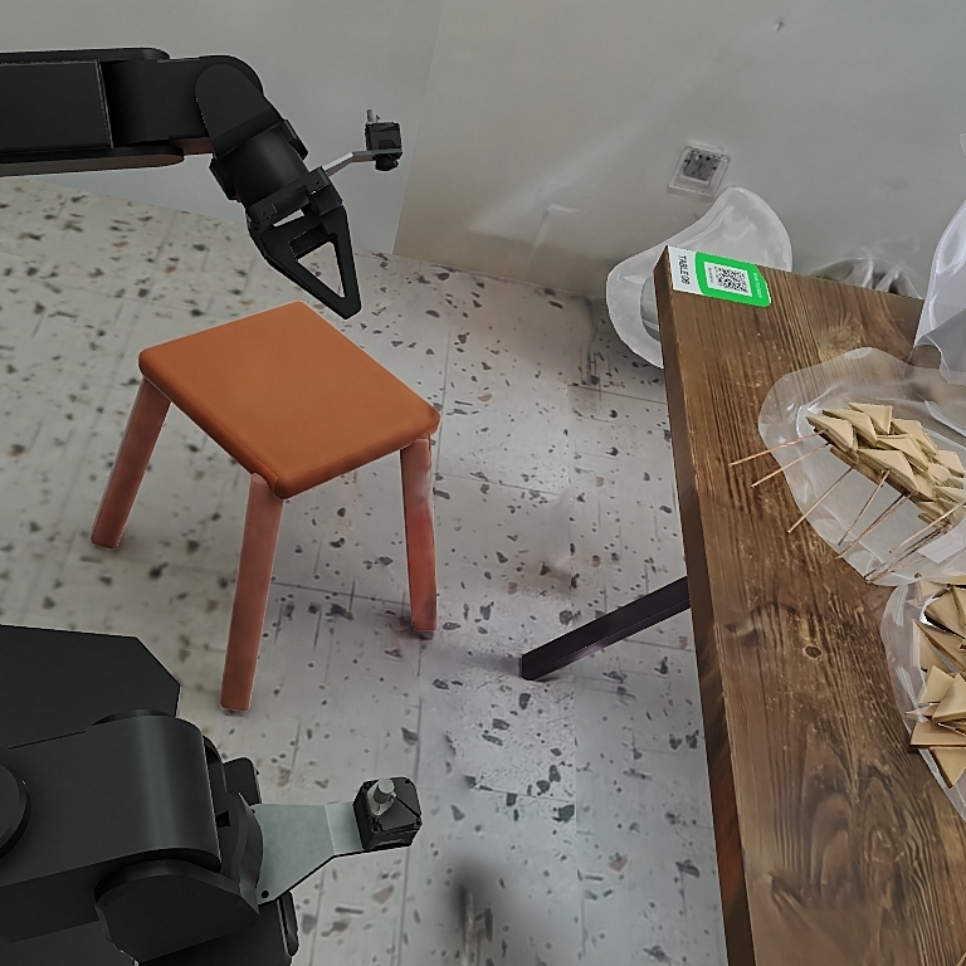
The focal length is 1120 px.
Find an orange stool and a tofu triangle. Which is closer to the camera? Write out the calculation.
Orange stool: at (267, 408), depth ≈ 141.2 cm
Tofu triangle: at (943, 759), depth ≈ 92.4 cm
Compare the depths: 92.4 < 141.2
Answer: tofu triangle
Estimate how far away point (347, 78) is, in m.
2.105
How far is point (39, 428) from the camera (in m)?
1.876
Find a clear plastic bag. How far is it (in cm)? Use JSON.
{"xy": [910, 697], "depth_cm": 95.3}
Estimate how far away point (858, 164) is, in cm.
220.0
